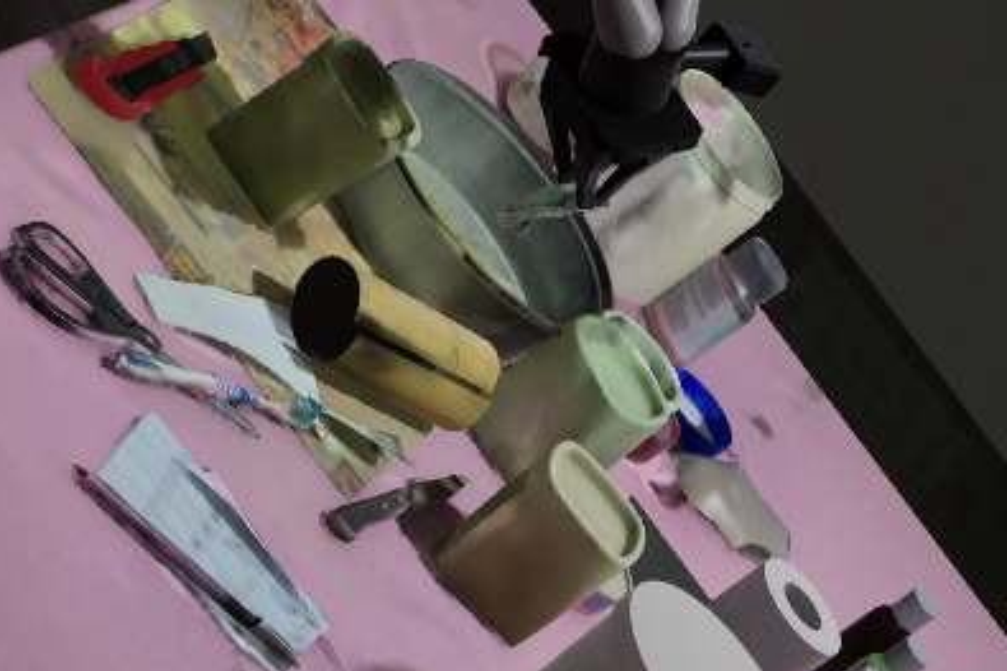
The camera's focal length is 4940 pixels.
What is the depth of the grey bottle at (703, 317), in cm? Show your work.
Real size ≈ 5.3 cm
Edge pixels: (678, 282), (721, 341)
Size in the image = √((721 − 678)² + (341 − 282)²) = 73 px
Depth = focal length × real size / size in the image = 4940 × 5.3 / 73 = 358.7 cm
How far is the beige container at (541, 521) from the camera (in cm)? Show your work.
Real size ≈ 12.1 cm
Edge pixels: (471, 602), (616, 486)
Size in the image = √((616 − 471)² + (602 − 486)²) = 186 px
Depth = focal length × real size / size in the image = 4940 × 12.1 / 186 = 321.4 cm
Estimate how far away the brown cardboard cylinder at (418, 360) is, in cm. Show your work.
Real size ≈ 14.7 cm
Edge pixels: (295, 290), (491, 402)
Size in the image = √((491 − 295)² + (402 − 290)²) = 226 px
Depth = focal length × real size / size in the image = 4940 × 14.7 / 226 = 321.3 cm
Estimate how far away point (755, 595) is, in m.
2.875
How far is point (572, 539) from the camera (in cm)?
303.3
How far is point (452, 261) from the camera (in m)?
3.238
